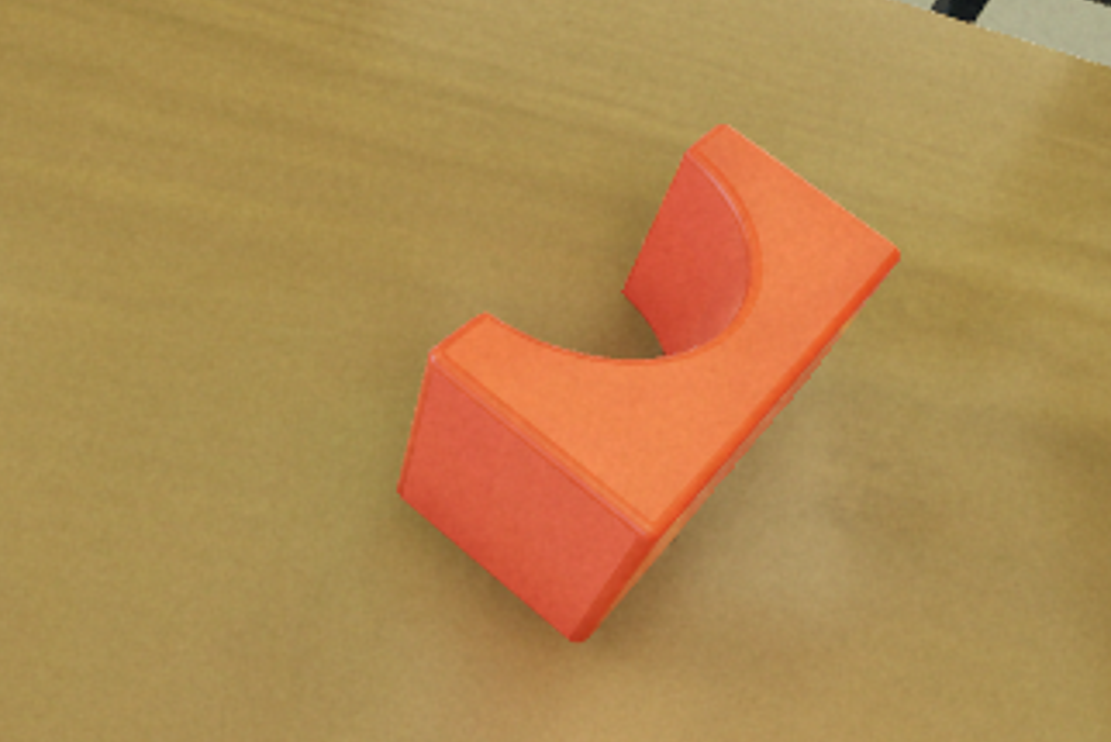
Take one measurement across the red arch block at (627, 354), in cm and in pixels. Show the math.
Actual size: about 6.3 cm
Edge pixels: (462, 550), (786, 168)
Size in the image = sqrt((786 - 462)^2 + (550 - 168)^2) = 501 px
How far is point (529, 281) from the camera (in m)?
0.15
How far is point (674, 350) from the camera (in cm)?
14.6
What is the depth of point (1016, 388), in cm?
16.8
